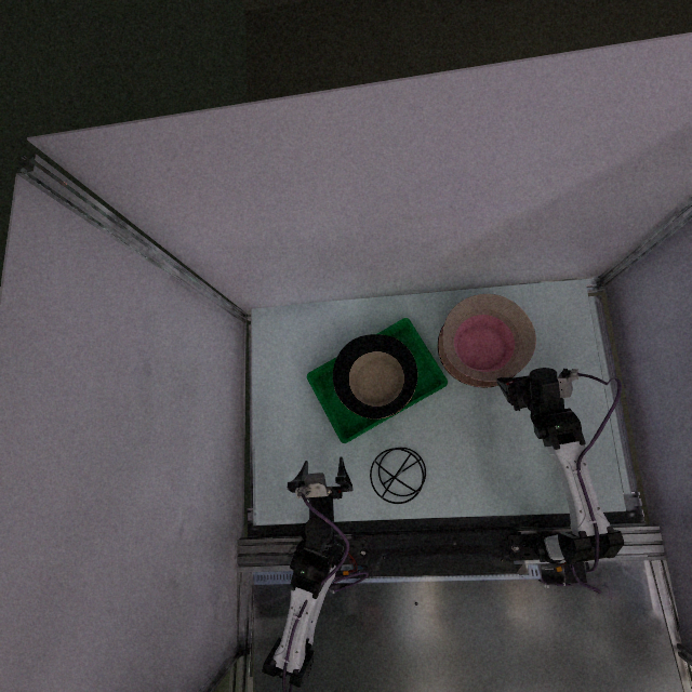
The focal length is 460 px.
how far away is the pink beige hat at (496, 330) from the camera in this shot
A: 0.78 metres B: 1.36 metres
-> B: 1.36 metres
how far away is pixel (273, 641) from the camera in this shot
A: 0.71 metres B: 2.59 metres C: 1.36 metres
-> C: 1.36 metres
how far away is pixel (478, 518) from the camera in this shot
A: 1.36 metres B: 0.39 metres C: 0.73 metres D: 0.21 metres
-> A: 1.36 metres
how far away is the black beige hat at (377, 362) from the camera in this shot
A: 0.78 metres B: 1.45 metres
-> B: 1.45 metres
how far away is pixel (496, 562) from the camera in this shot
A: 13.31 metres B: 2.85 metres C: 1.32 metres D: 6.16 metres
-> C: 1.32 metres
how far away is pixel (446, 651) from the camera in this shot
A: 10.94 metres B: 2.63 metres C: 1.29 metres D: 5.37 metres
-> C: 1.29 metres
